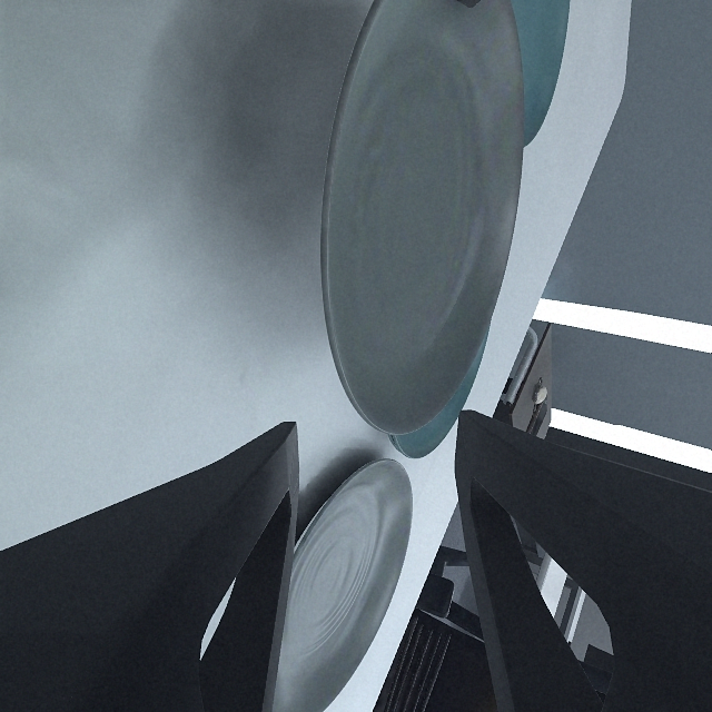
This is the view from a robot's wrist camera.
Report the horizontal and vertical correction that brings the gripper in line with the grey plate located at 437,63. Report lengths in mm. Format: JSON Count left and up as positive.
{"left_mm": -28, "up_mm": 76}
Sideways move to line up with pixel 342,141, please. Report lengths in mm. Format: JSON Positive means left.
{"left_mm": 8}
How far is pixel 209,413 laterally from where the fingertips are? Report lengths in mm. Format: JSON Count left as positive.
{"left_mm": 70}
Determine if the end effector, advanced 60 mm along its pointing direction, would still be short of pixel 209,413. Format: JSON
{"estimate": true}
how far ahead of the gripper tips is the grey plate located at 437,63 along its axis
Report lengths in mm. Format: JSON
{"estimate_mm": 150}
